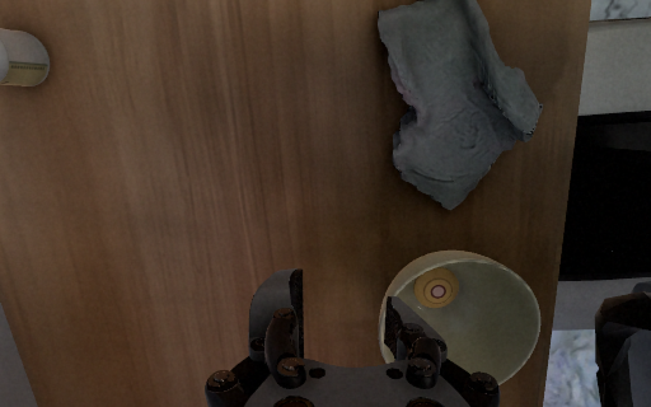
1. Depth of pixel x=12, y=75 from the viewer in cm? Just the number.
25.2
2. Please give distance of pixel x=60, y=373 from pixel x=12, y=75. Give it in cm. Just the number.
27.0
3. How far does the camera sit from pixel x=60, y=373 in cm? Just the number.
36.0
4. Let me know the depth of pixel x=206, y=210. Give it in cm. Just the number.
31.4
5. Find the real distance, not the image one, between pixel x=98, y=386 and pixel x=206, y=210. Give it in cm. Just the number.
21.1
